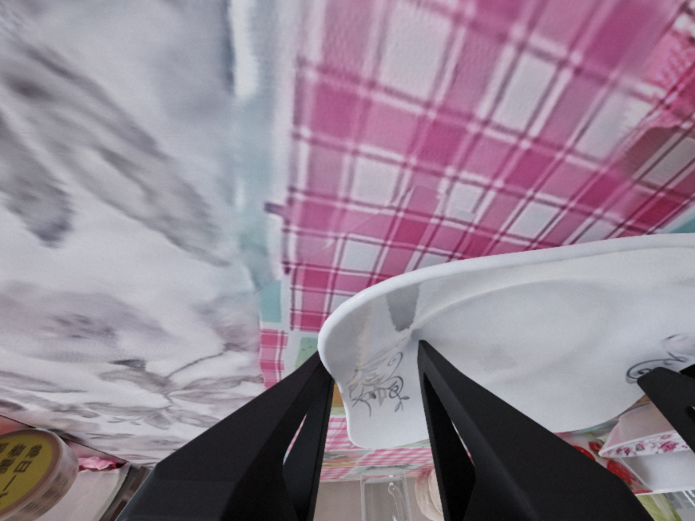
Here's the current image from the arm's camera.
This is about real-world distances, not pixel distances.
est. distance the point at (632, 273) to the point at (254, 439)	0.119 m
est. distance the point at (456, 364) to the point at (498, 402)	0.078 m
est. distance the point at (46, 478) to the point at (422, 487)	0.490 m
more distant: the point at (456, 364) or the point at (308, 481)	the point at (456, 364)
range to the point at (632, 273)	0.069 m
